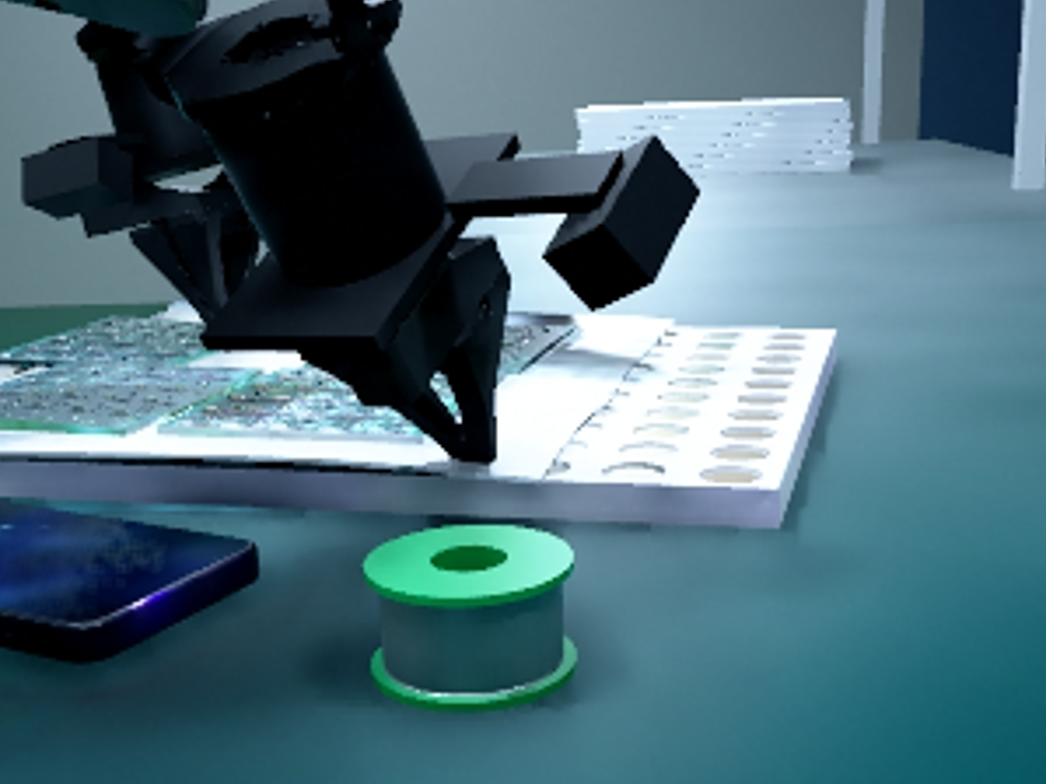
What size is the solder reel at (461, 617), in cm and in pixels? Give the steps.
Actual size ≈ 4.6 cm
Opposite edges: (381, 621), (562, 614)
Apparent size = √((562 − 381)² + (621 − 614)²) = 181 px
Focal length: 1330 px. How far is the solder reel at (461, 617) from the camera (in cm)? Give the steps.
Depth = focal length × actual size ÷ apparent size = 1330 × 4.6 ÷ 181 = 33.8 cm
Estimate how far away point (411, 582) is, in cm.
32.6
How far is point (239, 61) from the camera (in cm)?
37.9
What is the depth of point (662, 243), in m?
0.361
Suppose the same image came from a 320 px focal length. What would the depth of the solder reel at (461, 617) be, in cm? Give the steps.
Depth = focal length × actual size ÷ apparent size = 320 × 4.6 ÷ 181 = 8.1 cm
